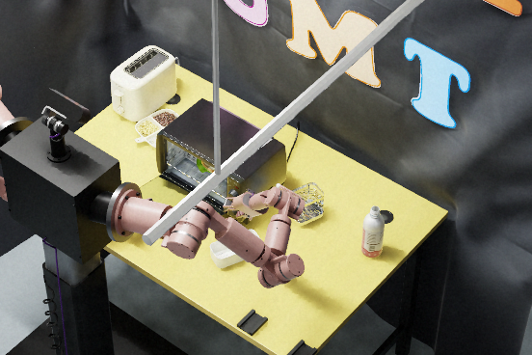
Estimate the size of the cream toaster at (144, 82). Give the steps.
True size ~ 26.9 cm
Edge pixels: (112, 106), (175, 59)
Size in pixels = sqrt((175 - 112)**2 + (106 - 59)**2) = 79 px
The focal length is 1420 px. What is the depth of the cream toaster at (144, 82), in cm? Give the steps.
Depth = focal length * true size / size in pixels = 1420 * 26.9 / 79 = 483.5 cm
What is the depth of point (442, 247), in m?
4.739
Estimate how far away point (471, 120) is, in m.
4.224
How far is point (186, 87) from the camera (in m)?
5.014
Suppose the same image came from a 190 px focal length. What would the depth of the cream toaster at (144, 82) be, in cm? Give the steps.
Depth = focal length * true size / size in pixels = 190 * 26.9 / 79 = 64.7 cm
